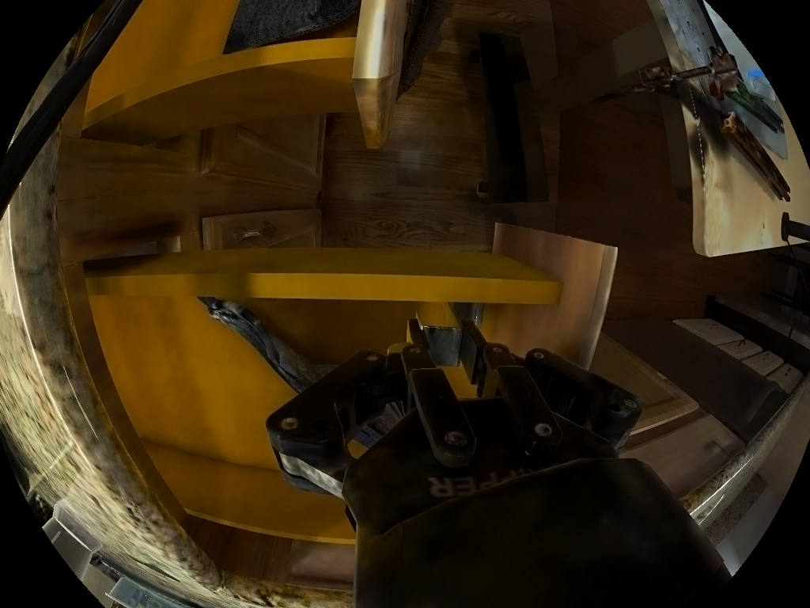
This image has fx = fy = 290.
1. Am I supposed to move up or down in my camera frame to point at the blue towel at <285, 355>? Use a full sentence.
For pointing at the blue towel at <285, 355>, the required shift in the wrist image is down.
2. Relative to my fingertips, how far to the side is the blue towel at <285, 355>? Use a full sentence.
The off-center distance of the blue towel at <285, 355> from the gripper centerline is 9.9 centimeters to the left.
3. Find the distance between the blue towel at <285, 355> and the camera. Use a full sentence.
From where the picture was taken, the blue towel at <285, 355> is about 18.0 centimeters away.
